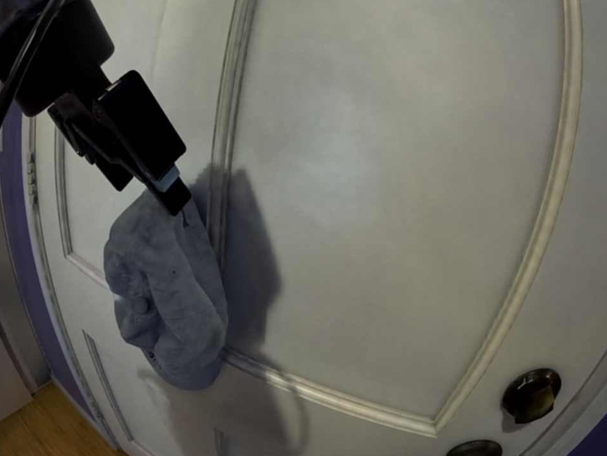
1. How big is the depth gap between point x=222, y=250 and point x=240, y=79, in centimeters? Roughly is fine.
5
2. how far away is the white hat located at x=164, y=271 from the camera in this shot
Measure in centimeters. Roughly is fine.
19
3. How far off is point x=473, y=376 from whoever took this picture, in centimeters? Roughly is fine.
21
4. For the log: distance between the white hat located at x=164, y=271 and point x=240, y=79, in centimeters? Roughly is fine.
17
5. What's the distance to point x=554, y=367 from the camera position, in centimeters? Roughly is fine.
17
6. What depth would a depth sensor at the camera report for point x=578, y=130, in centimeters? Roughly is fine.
13
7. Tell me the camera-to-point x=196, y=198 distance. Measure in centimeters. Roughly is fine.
26
